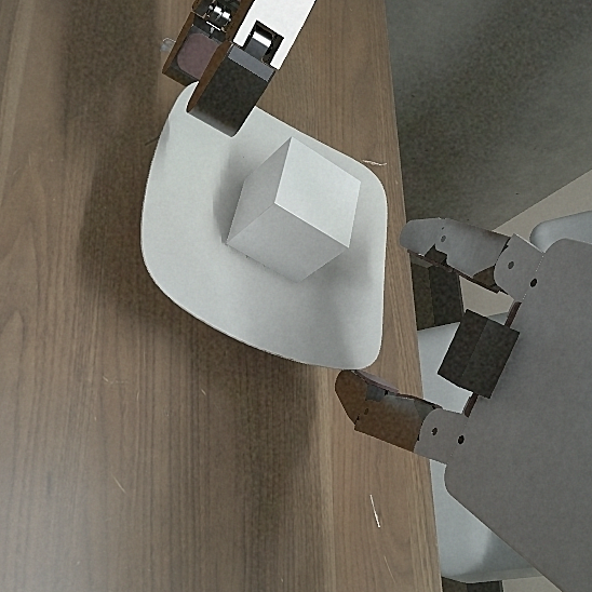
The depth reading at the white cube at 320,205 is 0.57 metres.
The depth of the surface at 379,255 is 0.66 metres.
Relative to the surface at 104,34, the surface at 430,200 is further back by 1.18 metres.
